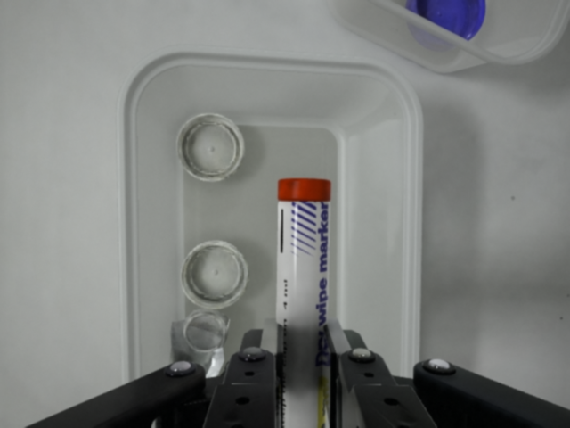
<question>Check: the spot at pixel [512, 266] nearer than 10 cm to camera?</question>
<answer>No</answer>
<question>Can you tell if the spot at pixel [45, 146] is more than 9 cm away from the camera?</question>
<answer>Yes</answer>
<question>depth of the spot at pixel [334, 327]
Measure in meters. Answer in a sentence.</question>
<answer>From the viewpoint of this photo, the spot at pixel [334, 327] is 0.131 m away.</answer>
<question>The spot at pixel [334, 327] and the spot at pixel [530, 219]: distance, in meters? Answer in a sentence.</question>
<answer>The spot at pixel [334, 327] and the spot at pixel [530, 219] sit about 0.165 m from each other.</answer>
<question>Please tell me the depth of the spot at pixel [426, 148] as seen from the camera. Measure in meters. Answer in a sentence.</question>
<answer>Seen from the camera, the spot at pixel [426, 148] lies at a depth of 0.214 m.</answer>
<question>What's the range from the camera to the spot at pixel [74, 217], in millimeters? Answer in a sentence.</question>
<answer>The camera sees the spot at pixel [74, 217] at a depth of 183 mm.</answer>
